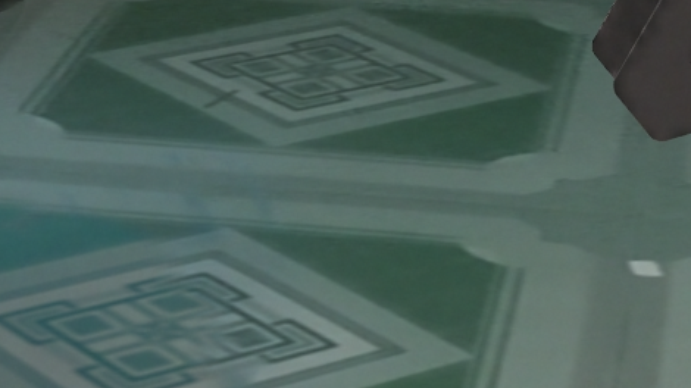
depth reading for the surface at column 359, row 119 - 178 cm.
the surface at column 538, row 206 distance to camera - 164 cm.
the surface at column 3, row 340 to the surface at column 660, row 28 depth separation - 90 cm.
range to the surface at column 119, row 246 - 156 cm.
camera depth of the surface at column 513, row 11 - 201 cm.
